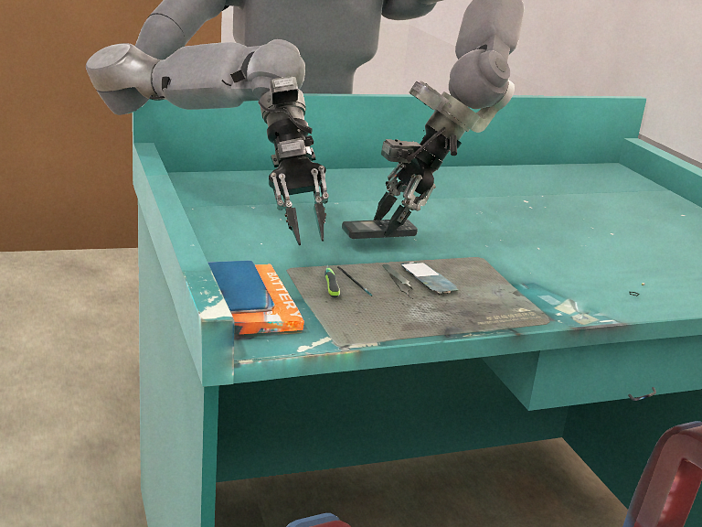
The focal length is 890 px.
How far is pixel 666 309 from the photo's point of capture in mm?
1423

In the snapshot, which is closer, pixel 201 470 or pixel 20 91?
pixel 201 470

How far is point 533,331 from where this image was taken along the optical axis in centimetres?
131.2

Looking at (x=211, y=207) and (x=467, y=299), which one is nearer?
(x=467, y=299)

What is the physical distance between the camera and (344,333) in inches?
49.33

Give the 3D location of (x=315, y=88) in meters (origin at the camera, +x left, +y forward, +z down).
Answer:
(0.078, 1.966, -0.386)

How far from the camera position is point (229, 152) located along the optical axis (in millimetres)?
1846

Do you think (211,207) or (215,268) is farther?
(211,207)

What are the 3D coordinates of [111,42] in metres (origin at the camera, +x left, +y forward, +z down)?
(0.827, 3.083, -0.763)

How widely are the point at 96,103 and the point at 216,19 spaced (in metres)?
0.52

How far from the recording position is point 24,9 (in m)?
2.95

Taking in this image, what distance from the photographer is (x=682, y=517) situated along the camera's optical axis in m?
1.33

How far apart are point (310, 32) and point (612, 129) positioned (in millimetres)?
772

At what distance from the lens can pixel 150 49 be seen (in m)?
1.72

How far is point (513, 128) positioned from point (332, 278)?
84.3cm

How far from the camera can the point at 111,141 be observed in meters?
3.22

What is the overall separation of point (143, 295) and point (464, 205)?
679 mm
